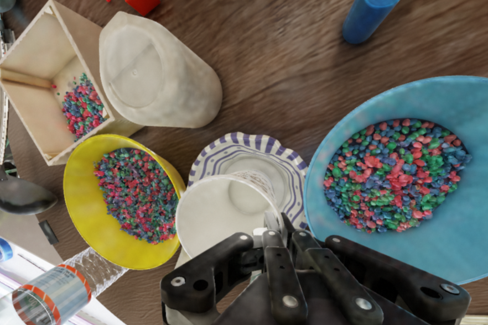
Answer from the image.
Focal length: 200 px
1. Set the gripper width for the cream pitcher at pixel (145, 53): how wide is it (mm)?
Just about 78 millimeters.
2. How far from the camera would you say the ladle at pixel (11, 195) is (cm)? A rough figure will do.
Somewhere near 30 centimeters.
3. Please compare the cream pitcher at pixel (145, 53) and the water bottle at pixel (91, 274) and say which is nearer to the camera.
The cream pitcher is closest.
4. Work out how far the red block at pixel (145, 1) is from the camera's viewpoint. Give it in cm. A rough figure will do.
It's about 22 centimeters away.
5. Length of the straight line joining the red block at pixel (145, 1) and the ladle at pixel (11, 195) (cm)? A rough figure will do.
Somewhere around 33 centimeters.
